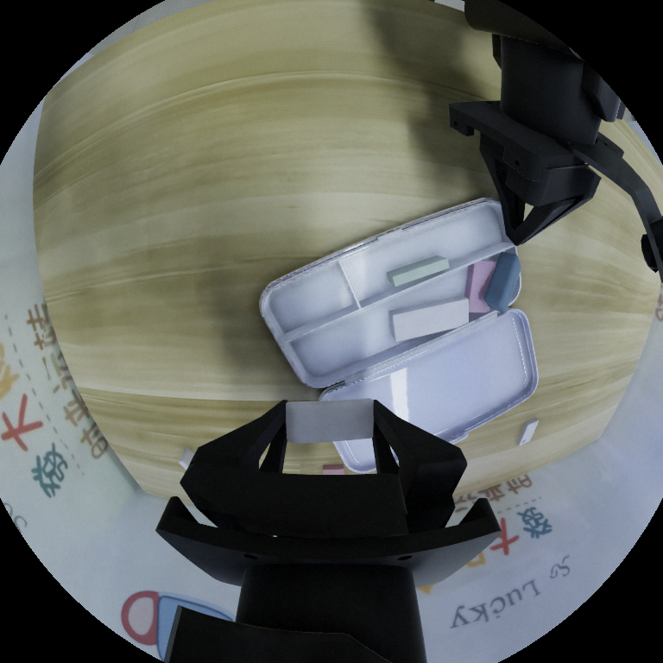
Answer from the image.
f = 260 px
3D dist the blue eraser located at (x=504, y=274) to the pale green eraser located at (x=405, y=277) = 0.080 meters
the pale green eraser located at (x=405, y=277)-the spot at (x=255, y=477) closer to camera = the spot at (x=255, y=477)
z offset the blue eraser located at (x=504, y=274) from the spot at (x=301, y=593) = 0.119 meters
